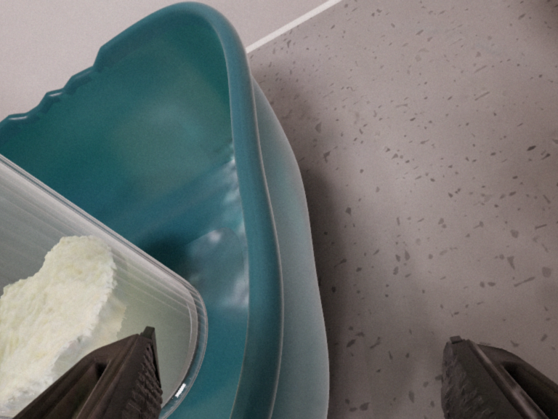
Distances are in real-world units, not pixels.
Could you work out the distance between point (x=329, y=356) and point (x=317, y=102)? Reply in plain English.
The distance from point (x=329, y=356) to point (x=317, y=102) is 12.8 cm.
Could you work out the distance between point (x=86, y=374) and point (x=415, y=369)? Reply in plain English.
The distance from point (x=86, y=374) to point (x=415, y=369) is 12.1 cm.
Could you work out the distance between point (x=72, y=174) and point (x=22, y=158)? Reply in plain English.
The distance from point (x=72, y=174) to point (x=22, y=158) is 2.5 cm.
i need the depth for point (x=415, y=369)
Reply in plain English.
Point (x=415, y=369) sits 16.3 cm from the camera.
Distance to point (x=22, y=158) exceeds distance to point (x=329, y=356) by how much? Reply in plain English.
The depth of point (x=22, y=158) exceeds that of point (x=329, y=356) by 7.8 cm.
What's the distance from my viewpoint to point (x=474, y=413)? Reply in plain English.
Point (x=474, y=413) sits 6.6 cm from the camera.
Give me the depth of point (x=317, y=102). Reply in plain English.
From the lens, point (x=317, y=102) is about 25.4 cm away.
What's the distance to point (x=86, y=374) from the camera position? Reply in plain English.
The photo places point (x=86, y=374) at a depth of 7.0 cm.
